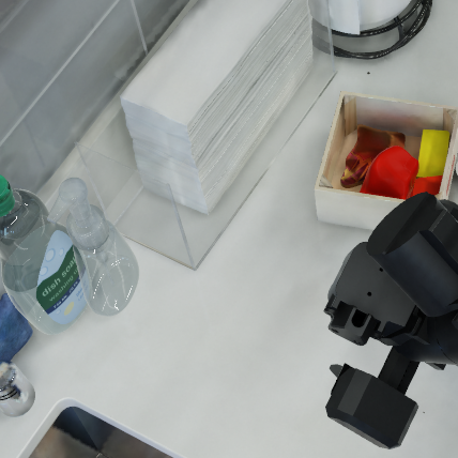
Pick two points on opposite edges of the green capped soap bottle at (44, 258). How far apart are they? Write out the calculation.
True span ~ 7.3 cm
Edges: (1, 271), (73, 250)
Span in pixels = sqrt((73 - 1)**2 + (271 - 250)**2) = 75 px
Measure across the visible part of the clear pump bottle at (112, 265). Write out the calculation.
True span ~ 6.5 cm
Edges: (81, 287), (133, 252)
Span in pixels = sqrt((133 - 81)**2 + (287 - 252)**2) = 63 px
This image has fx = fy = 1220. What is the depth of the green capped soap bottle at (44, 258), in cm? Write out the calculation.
Depth = focal length * true span / span in pixels = 1220 * 7.3 / 75 = 118.7 cm
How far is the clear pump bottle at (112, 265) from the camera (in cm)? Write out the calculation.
Depth = focal length * true span / span in pixels = 1220 * 6.5 / 63 = 125.9 cm
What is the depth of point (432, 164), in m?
1.301
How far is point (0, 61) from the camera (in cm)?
109.4
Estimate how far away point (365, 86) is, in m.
1.400
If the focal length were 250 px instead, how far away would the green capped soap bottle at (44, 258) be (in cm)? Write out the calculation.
Depth = focal length * true span / span in pixels = 250 * 7.3 / 75 = 24.3 cm
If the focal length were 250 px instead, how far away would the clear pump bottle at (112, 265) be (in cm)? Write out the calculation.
Depth = focal length * true span / span in pixels = 250 * 6.5 / 63 = 25.8 cm
